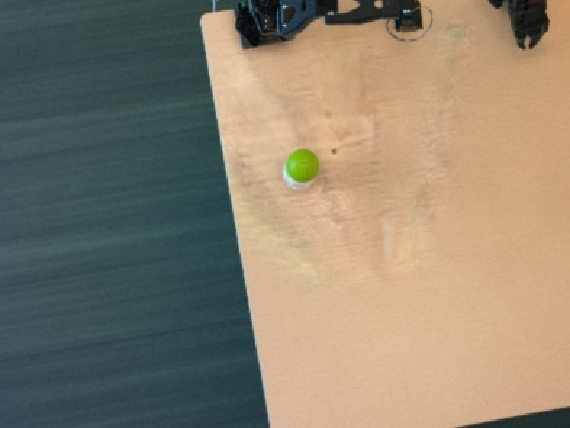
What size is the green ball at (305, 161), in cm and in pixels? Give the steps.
Actual size ≈ 6.2 cm
Edges: (290, 178), (314, 153)
Apparent size = sqrt((314 - 290)^2 + (178 - 153)^2) = 35 px
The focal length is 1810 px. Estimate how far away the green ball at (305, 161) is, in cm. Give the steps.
Distance from the camera = focal length * actual size / apparent size = 1810 * 6.2 / 35 = 320.6 cm
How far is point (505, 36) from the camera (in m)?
3.44
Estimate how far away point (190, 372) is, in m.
4.01
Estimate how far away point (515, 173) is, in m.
3.41
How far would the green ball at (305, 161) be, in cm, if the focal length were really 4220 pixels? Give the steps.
Distance from the camera = focal length * actual size / apparent size = 4220 * 6.2 / 35 = 747.5 cm
